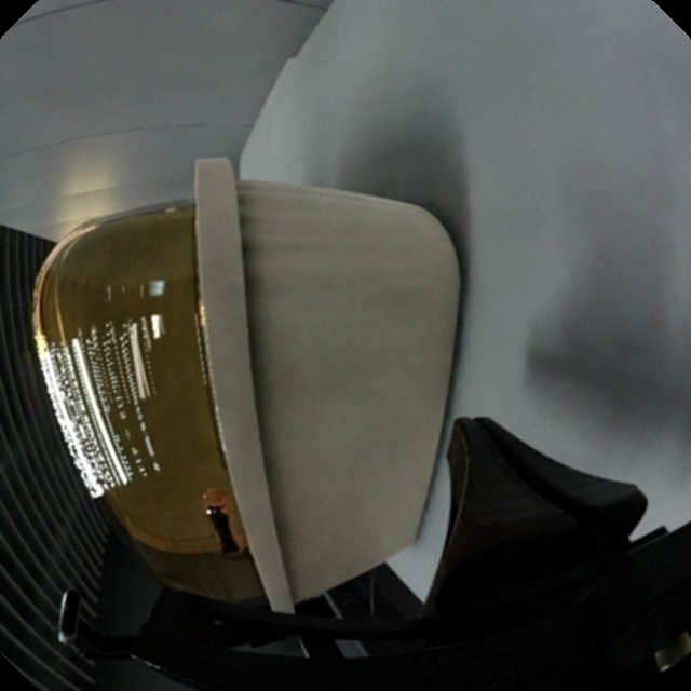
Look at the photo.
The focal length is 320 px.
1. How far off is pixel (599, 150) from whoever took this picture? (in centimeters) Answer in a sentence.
From the viewpoint of this photo, pixel (599, 150) is 8.3 cm away.
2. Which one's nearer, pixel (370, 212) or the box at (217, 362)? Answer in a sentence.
Looking at pixel (370, 212) and the box at (217, 362), the camera sits closer to the box at (217, 362).
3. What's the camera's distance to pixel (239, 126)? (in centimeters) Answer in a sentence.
Along the camera's viewing axis, pixel (239, 126) is 59.9 cm out.
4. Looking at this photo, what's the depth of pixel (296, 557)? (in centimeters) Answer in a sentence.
The z-distance from the camera to pixel (296, 557) is 16.8 cm.
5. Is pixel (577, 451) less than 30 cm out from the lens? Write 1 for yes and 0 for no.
1
